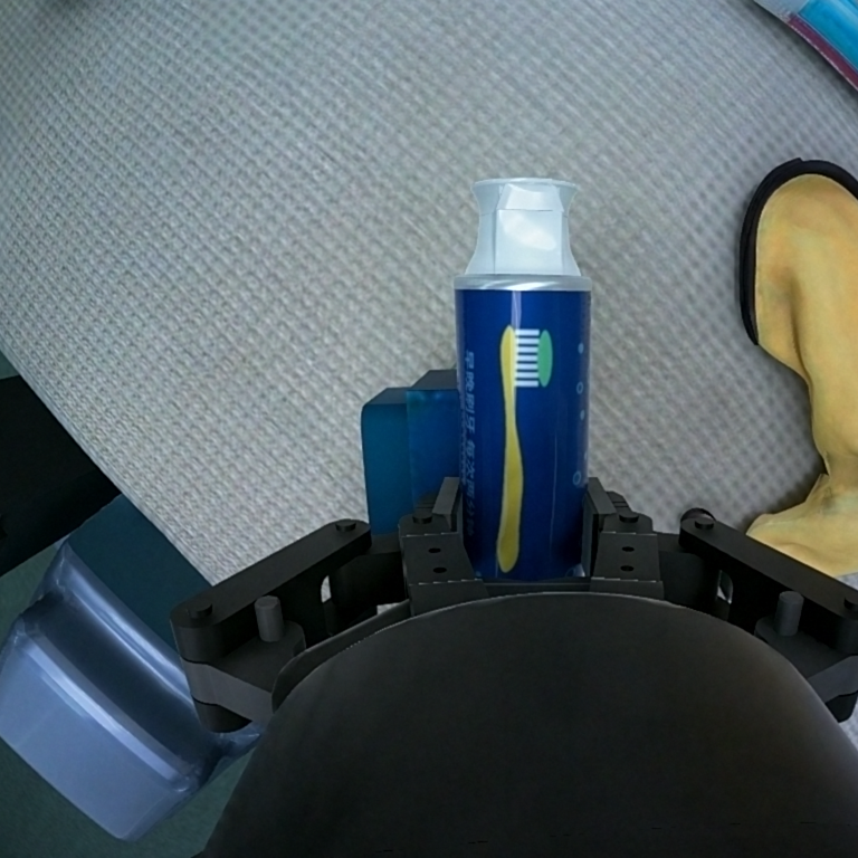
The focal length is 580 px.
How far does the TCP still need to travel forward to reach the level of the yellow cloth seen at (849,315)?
127 millimetres along the approach axis.
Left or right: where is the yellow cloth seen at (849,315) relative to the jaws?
Right, as far as I can tell.
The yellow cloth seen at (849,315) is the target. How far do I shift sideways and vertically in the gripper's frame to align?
The gripper should go 193 millimetres to the right and 67 millimetres up.
